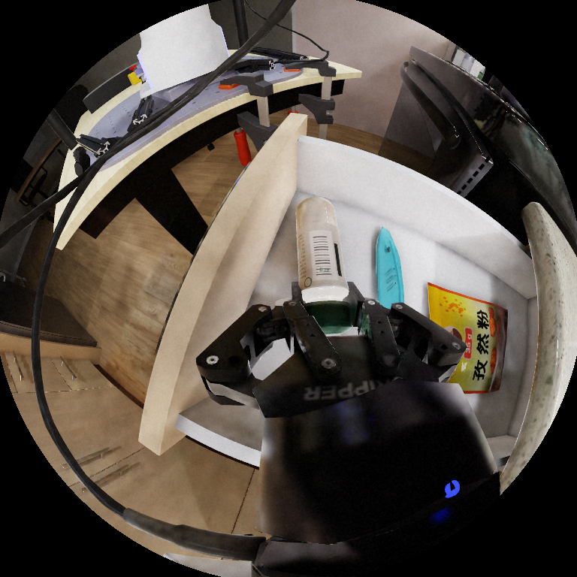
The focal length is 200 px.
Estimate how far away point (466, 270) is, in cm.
19.5
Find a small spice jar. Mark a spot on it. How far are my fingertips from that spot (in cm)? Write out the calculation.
Where the fingertips would meet: at (321, 290), depth ≈ 17.2 cm
Small spice jar: at (314, 212), depth ≈ 16.0 cm
Ahead = object depth - fingertip depth = 16.0 - 17.2 = -1.2 cm
Right of the fingertips ≈ -0.7 cm
Down from the fingertips ≈ -6.4 cm
Distance = √(ahead² + right² + down²) = √((-1.2)² + (-0.7)² + (-6.4)²) = 6.5 cm
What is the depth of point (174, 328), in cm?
9.8
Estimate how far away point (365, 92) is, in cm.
95.6
